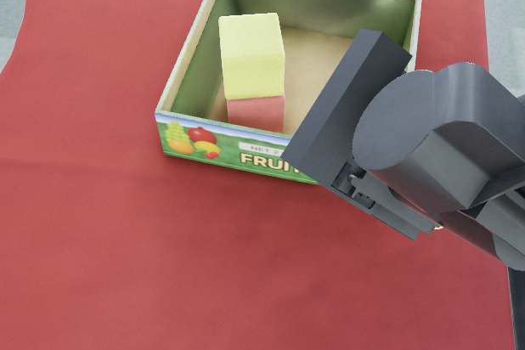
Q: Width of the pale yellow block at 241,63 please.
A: 6.0 centimeters
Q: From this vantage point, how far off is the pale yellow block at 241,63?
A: 56.6 centimeters
